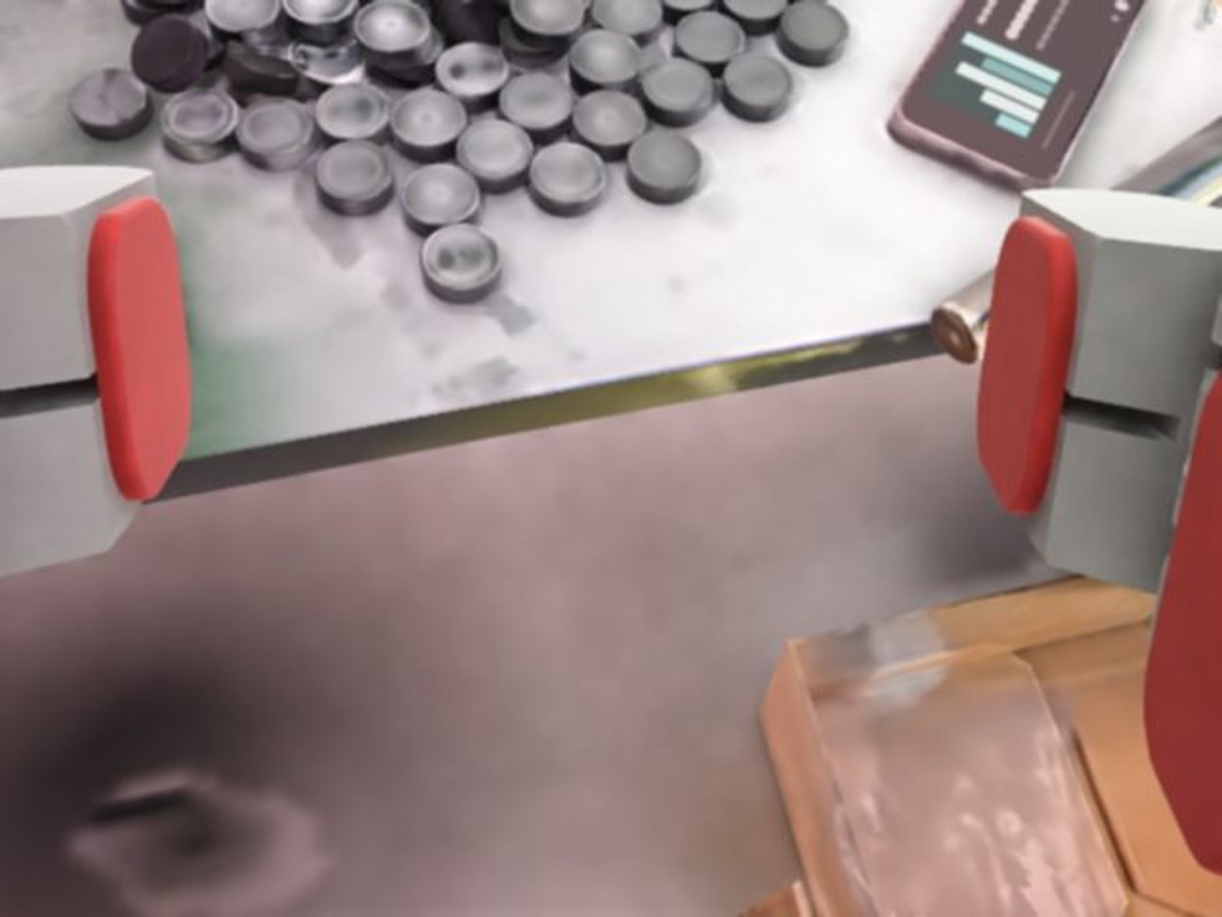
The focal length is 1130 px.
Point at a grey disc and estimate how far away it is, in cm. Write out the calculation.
Location: (275, 138)
Edges: (238, 147), (312, 122)
Apparent size = √((312 - 238)² + (147 - 122)²) = 78 px
Physical size ≈ 3.3 cm
Depth = focal length × physical size / apparent size = 1130 × 3.3 / 78 = 47.8 cm
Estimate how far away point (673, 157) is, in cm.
49.7
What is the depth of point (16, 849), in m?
1.007
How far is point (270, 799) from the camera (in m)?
1.038
